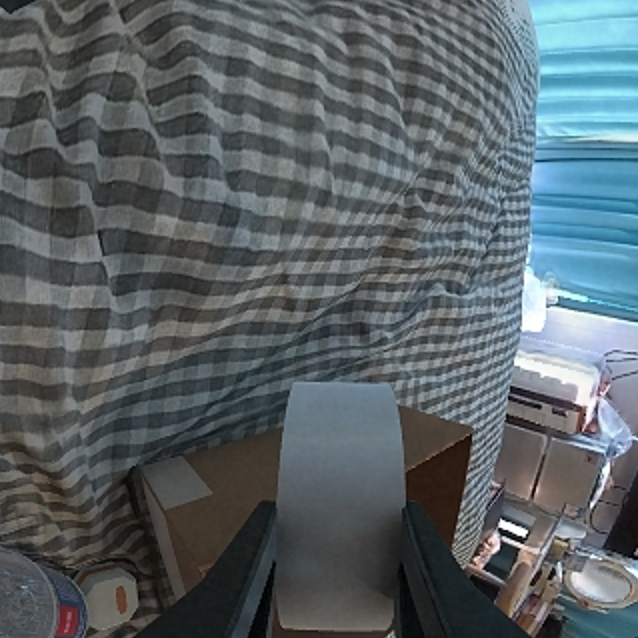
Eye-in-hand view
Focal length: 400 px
From this vantage point, how far off is the point at [487, 185], in m? Number only.
0.426

How far does the camera sit from the point at [77, 203], in m? Number only.
0.126

In this image, which is closer: the point at [423, 485] or the point at [29, 105]?
point at [29, 105]

